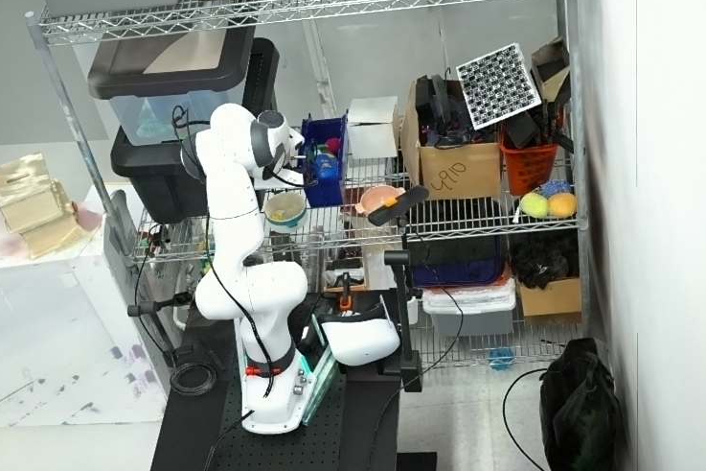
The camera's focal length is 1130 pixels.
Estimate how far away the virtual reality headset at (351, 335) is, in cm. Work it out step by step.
Real size: about 18.5 cm
Endpoints: (322, 344), (393, 323)
Size in the image = sqrt((393 - 322)^2 + (344 - 323)^2) = 74 px
Depth = focal length * real size / size in the image = 1130 * 18.5 / 74 = 282.5 cm
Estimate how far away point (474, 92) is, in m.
3.261
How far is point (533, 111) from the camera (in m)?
3.225
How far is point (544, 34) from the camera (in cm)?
419.0
